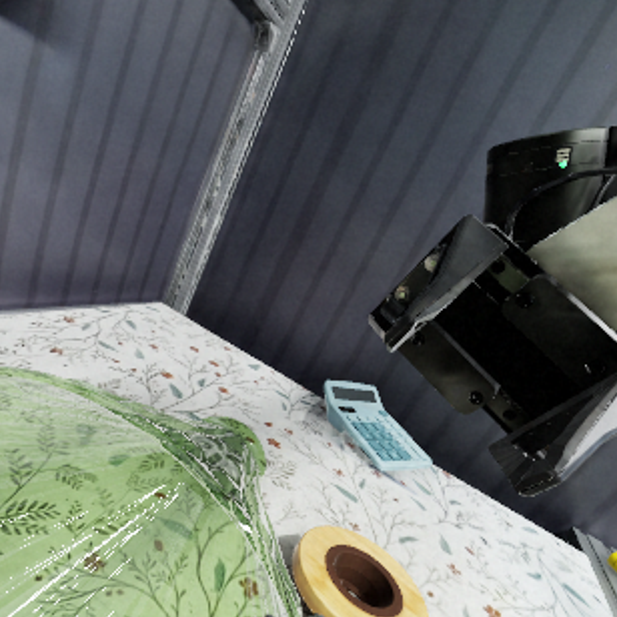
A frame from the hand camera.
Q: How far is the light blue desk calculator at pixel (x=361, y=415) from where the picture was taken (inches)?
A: Approx. 24.1 in.
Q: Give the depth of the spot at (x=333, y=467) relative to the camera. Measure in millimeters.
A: Approx. 492 mm.
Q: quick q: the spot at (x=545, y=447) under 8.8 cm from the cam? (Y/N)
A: N.
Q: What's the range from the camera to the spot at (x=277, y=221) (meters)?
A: Approx. 0.787 m.
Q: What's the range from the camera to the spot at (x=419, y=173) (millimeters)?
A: Approx. 723 mm.
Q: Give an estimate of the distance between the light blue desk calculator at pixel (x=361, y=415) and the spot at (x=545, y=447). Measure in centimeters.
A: Approx. 41.2 cm.
